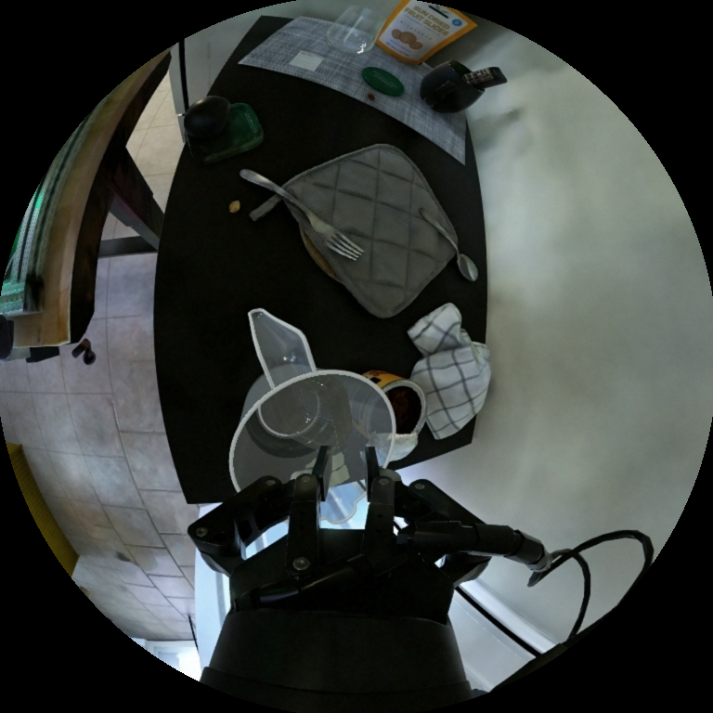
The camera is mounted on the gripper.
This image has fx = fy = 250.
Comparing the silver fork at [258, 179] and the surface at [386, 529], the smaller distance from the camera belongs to the surface at [386, 529].
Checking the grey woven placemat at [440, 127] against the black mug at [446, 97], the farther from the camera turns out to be the grey woven placemat.
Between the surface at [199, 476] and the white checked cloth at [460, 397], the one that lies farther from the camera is the white checked cloth at [460, 397].
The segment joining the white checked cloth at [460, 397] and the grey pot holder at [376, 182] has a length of 0.311 m.
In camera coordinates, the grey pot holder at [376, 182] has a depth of 0.263 m.
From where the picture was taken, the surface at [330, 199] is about 0.242 m away.
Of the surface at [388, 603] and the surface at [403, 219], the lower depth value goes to the surface at [388, 603].
